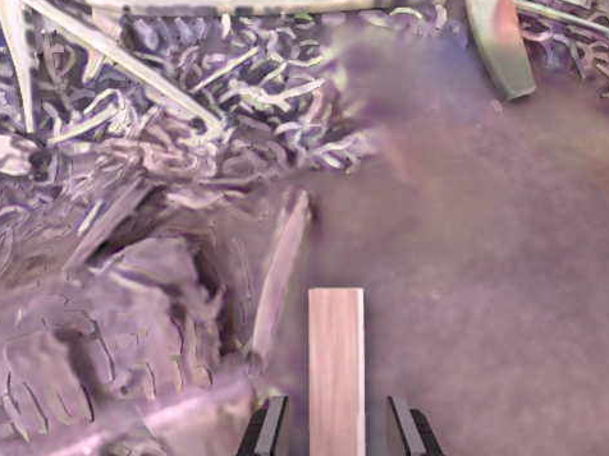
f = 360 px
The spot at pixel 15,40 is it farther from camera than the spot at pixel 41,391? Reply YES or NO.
YES
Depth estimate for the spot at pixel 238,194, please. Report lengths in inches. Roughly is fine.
9 inches
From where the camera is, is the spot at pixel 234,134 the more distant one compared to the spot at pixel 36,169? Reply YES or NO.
NO
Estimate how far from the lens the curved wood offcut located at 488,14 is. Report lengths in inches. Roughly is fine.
8 inches
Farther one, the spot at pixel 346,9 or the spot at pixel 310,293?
the spot at pixel 346,9
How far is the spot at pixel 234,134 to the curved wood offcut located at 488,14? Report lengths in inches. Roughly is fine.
7 inches
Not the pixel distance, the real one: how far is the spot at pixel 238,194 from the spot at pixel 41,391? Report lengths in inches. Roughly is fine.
5 inches
